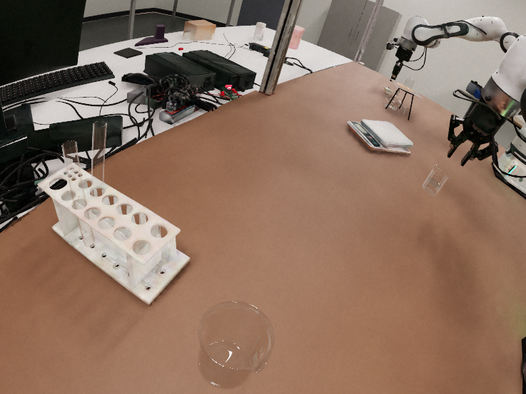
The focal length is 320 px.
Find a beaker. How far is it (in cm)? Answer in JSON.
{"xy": [223, 362], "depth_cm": 37.1}
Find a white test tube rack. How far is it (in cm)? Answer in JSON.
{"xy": [113, 240], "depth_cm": 34.0}
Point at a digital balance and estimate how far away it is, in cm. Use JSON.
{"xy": [371, 133], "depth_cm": 91.6}
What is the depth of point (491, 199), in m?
0.947
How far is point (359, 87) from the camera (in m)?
1.357
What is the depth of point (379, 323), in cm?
47.5
